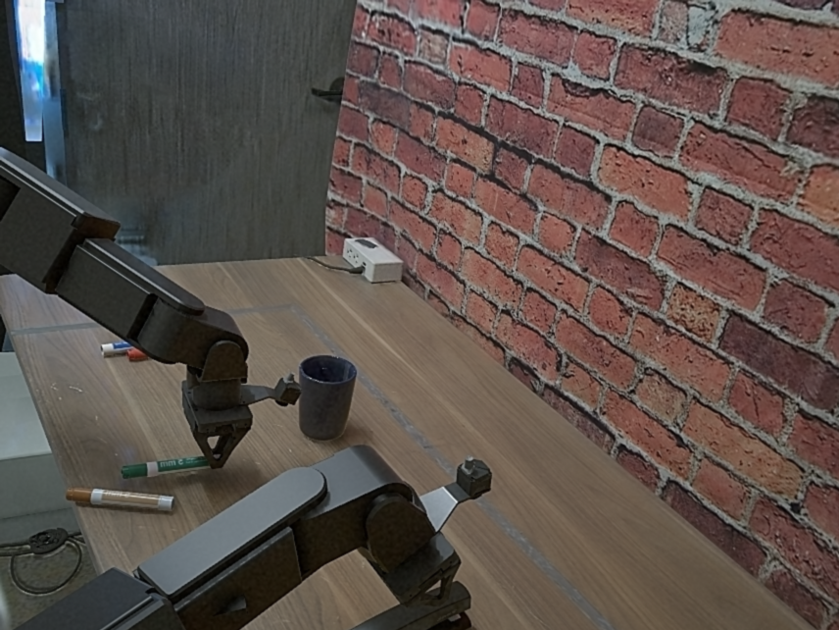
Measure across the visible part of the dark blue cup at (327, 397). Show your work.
Real span ≈ 12.4 cm
Edges: (327, 355), (327, 440)
Span in pixels = 440 − 355 = 85 px
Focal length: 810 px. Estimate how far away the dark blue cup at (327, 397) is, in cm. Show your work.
Depth = focal length × real span / span in pixels = 810 × 12.4 / 85 = 118.2 cm
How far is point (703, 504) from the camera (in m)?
1.157
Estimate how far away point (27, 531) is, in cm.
206.6
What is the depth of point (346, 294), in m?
1.616
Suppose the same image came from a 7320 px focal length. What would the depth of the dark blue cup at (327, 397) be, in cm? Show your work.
Depth = focal length × real span / span in pixels = 7320 × 12.4 / 85 = 1067.9 cm
